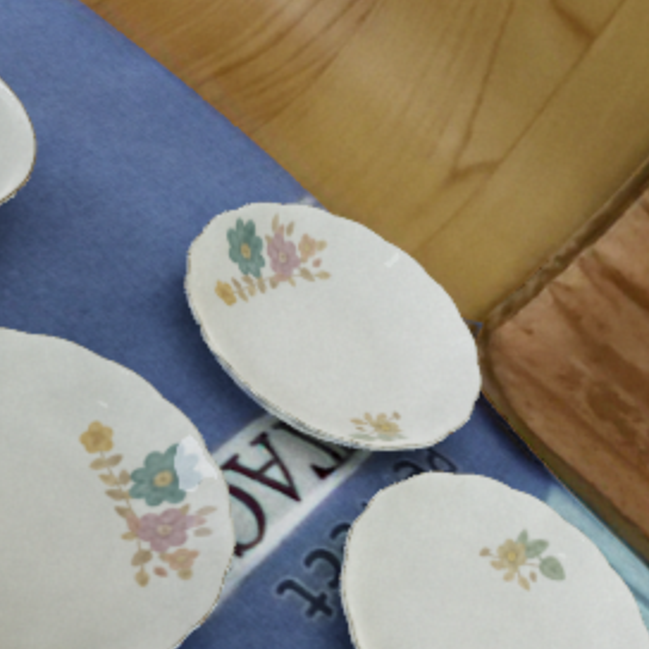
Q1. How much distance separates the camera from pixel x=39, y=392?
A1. 0.383 meters

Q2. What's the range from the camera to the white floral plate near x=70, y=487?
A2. 0.371 meters

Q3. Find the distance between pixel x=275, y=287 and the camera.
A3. 0.471 meters

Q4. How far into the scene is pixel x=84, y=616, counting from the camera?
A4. 0.344 meters

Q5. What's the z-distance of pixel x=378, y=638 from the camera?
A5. 0.378 meters

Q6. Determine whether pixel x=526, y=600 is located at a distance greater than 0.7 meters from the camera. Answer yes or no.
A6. no

